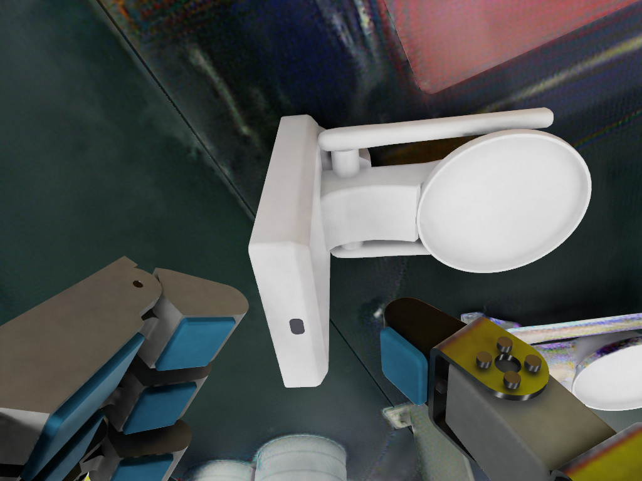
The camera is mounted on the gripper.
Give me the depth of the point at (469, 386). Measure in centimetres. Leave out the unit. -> 10.9
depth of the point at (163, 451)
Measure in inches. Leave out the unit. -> 6.1
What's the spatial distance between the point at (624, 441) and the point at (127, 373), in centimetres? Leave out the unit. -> 13.4
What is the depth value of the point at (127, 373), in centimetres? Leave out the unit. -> 13.7
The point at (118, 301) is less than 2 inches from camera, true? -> No
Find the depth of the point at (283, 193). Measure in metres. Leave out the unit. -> 0.196
